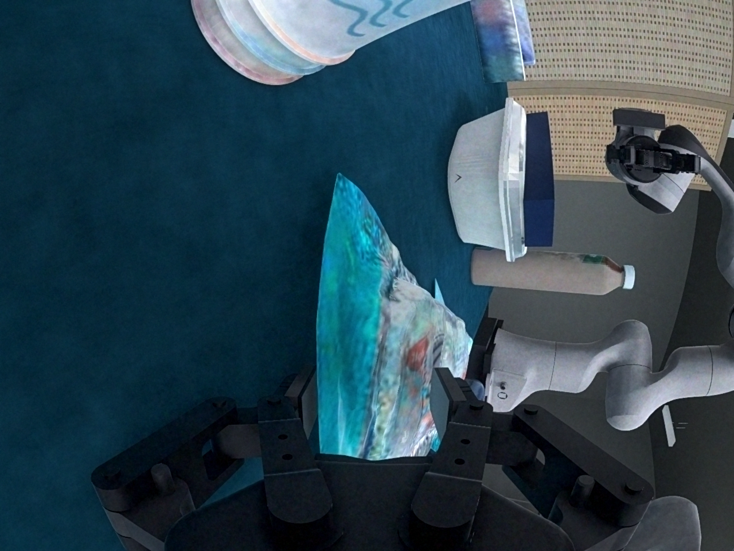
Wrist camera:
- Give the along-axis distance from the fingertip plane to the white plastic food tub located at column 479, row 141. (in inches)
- 7.4 in from the fingertips.
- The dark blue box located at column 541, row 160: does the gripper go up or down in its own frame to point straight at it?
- It's up.
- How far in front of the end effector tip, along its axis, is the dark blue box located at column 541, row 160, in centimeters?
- Still 15.7 cm.
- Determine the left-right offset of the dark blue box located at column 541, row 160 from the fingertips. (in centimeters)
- It's 15.9 cm right.
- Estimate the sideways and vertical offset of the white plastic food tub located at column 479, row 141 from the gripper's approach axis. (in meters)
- Move 0.104 m right and 0.170 m up.
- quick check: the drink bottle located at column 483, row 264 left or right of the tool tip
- From what I can see, right.
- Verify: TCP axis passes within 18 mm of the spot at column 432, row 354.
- Nope.
